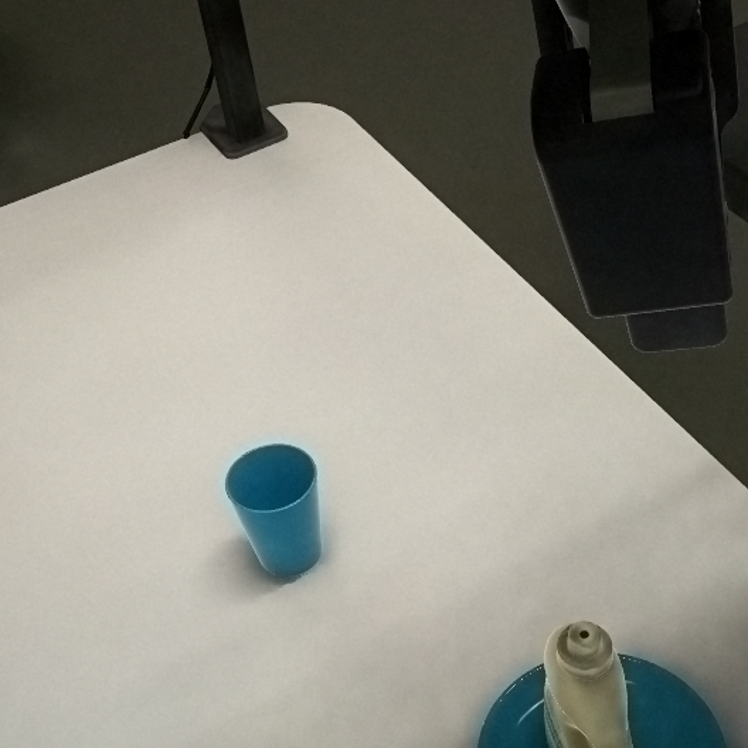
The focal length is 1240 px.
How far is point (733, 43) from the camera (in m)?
0.22
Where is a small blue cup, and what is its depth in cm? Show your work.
Location: (259, 496)
Edges: (268, 444), (279, 576)
Apparent span = √((279 − 268)² + (576 − 444)²) = 132 px
Real span ≈ 6.2 cm
Depth = focal length × real span / apparent span = 1240 × 6.2 / 132 = 58.2 cm
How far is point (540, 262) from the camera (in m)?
1.76
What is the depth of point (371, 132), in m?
2.03
